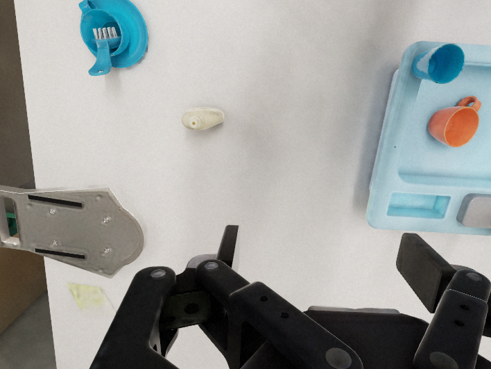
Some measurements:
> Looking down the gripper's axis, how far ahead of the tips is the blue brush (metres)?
0.319 metres
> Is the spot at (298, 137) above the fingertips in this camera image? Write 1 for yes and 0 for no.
1
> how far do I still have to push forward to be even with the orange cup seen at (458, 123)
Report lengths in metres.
0.324 metres
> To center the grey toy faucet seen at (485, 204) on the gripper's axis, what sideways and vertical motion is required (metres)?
right: 0.298 metres, down: 0.083 metres
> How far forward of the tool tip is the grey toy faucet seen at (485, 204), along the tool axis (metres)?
0.261 metres
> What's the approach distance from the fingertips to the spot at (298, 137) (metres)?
0.371 metres
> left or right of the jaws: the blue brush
left
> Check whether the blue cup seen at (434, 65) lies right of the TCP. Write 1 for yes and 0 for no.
1
